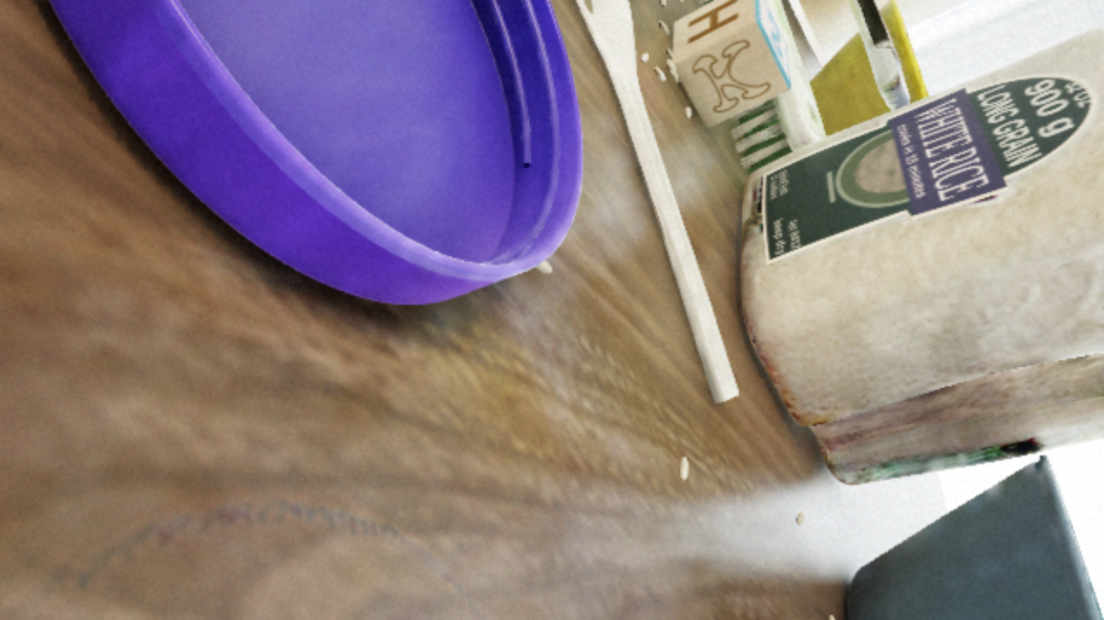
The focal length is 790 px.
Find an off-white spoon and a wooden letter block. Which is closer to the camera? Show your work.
Off-white spoon: at (606, 14), depth ≈ 22.9 cm
Wooden letter block: at (718, 82), depth ≈ 27.2 cm
Compare the depths: 22.9 < 27.2
Closer: off-white spoon
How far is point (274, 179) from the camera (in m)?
0.08
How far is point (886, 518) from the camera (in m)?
0.36
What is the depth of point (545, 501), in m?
0.13
